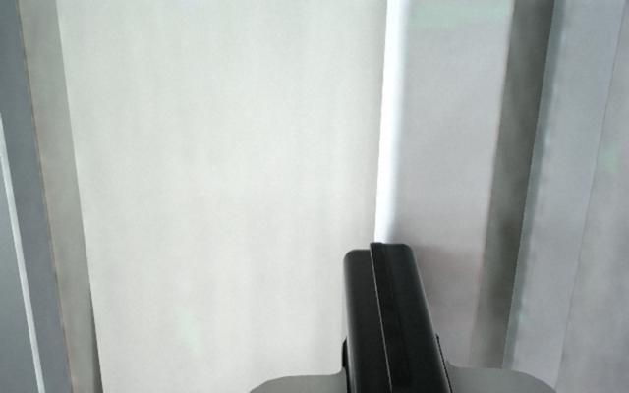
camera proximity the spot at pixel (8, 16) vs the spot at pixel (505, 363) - the spot at pixel (8, 16)
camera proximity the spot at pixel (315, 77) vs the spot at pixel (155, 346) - the spot at pixel (315, 77)
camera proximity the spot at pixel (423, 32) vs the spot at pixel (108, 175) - the spot at pixel (423, 32)
